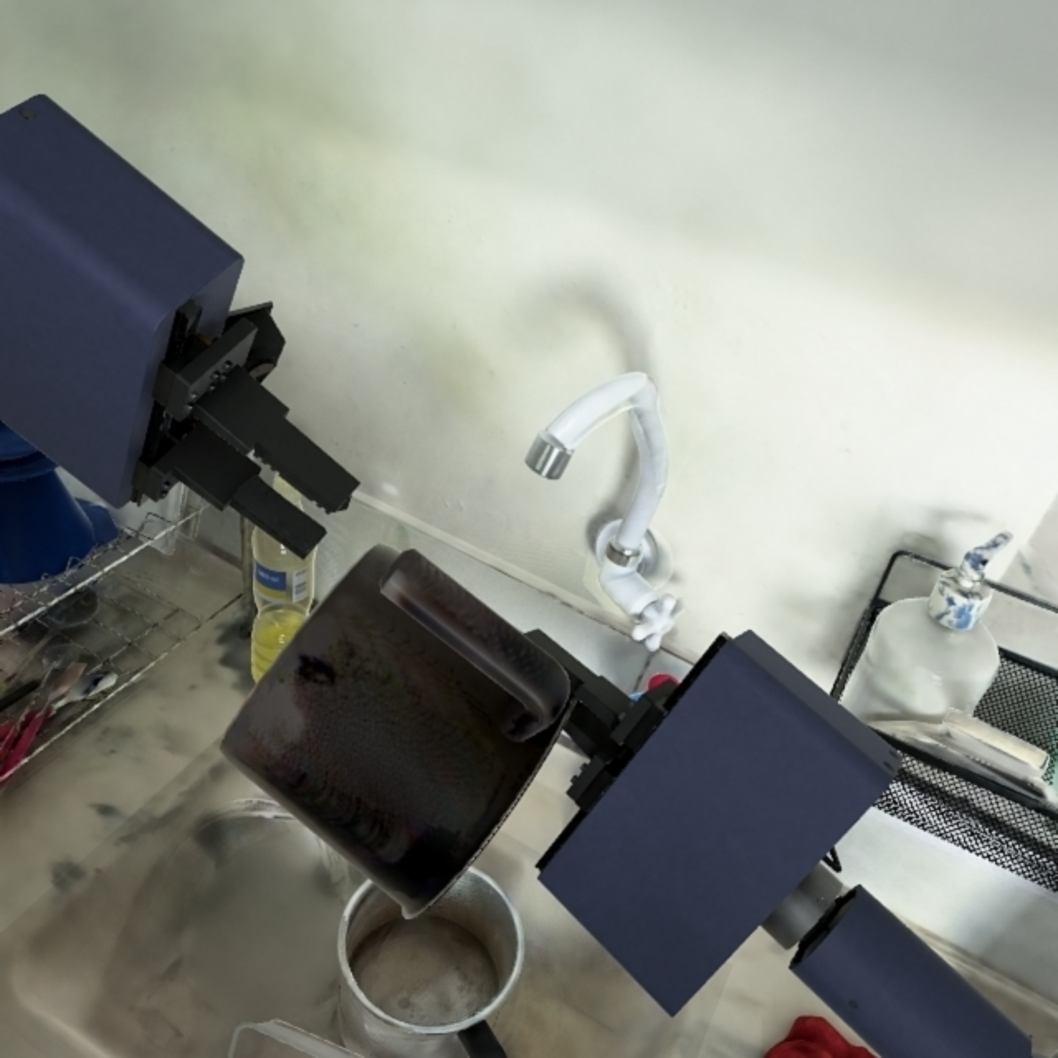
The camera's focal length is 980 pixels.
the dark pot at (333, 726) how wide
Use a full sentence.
Edge to edge, the dark pot at (333, 726) spans about 121 mm.

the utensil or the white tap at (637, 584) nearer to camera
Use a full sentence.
Between the utensil and the white tap at (637, 584), the lens is nearest to the white tap.

